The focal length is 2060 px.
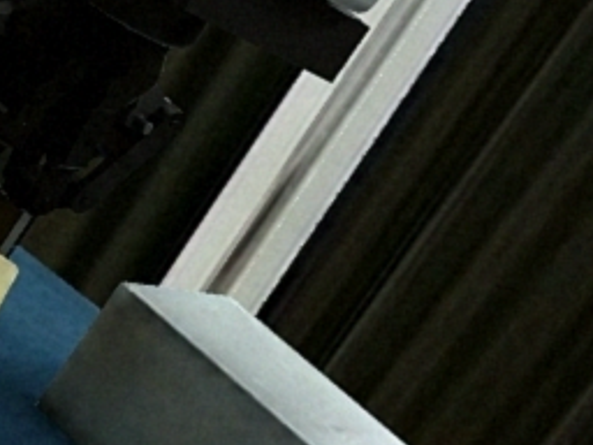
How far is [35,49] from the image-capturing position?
757 mm

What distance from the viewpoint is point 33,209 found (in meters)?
0.803

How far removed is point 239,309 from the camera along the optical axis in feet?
2.956

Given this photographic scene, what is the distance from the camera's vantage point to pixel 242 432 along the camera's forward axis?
797 mm

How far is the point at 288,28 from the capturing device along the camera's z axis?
0.734 meters

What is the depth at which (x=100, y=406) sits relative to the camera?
0.825 metres

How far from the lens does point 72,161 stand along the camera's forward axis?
0.794 metres

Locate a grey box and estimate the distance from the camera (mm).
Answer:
(142, 409), 817 mm

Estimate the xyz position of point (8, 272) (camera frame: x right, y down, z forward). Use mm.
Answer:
(-102, 18, 724)

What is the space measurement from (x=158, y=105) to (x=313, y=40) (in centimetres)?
10.2

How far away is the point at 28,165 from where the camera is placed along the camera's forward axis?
0.815 meters

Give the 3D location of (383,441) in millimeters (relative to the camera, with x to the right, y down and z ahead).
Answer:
(36, 90, 852)
